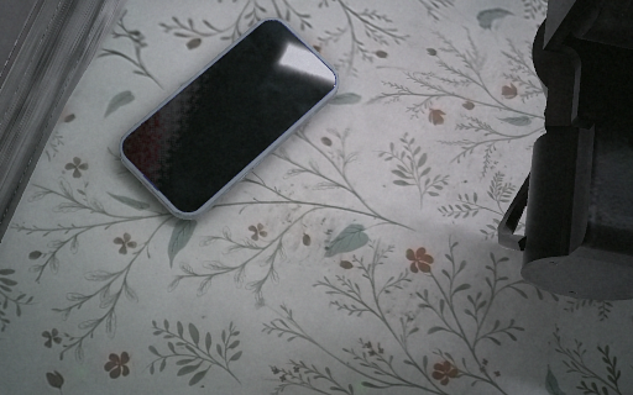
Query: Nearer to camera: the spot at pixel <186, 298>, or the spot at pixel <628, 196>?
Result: Closer: the spot at pixel <628, 196>
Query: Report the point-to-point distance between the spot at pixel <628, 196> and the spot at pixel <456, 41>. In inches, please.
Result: My estimate is 14 inches.
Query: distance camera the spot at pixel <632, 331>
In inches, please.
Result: 26 inches from the camera.
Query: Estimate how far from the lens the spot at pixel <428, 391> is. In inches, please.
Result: That's 25 inches.
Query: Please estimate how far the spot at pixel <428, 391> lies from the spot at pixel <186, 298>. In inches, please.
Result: About 7 inches apart.
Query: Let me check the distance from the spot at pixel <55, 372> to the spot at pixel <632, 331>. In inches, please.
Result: Somewhere around 15 inches.
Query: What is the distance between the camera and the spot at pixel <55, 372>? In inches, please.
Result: 25 inches.
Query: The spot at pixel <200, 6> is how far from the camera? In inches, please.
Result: It's about 28 inches away.
